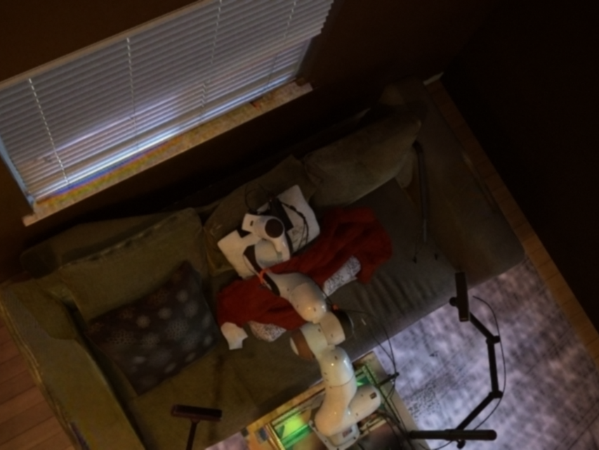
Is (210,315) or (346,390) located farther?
(210,315)

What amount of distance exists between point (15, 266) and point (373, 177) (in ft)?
5.471

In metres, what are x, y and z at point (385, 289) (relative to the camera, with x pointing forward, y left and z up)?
(3.615, -0.402, -0.302)

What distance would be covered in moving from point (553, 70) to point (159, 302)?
6.866ft

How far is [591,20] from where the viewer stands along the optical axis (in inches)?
127.72

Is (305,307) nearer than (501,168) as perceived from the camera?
Yes

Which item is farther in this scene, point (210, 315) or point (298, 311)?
point (210, 315)

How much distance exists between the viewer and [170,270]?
315.9 cm

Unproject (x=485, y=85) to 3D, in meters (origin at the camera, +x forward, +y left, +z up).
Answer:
(4.134, -0.999, 0.748)

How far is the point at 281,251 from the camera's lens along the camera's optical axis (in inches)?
110.70

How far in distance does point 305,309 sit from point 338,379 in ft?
0.851

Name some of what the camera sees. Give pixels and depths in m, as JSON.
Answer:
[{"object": "long thin dark pole", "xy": [422, 193], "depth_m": 3.542}, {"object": "cushion", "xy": [376, 159], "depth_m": 3.365}, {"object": "dark flower pillow", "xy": [171, 345], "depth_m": 3.182}]

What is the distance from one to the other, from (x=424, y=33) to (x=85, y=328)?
2016mm

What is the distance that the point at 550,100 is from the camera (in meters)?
3.718

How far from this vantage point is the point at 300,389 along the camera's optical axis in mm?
3403

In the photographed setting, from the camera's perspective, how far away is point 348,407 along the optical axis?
8.856 feet

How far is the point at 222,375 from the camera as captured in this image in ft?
11.079

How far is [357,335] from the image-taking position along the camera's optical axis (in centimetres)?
352.7
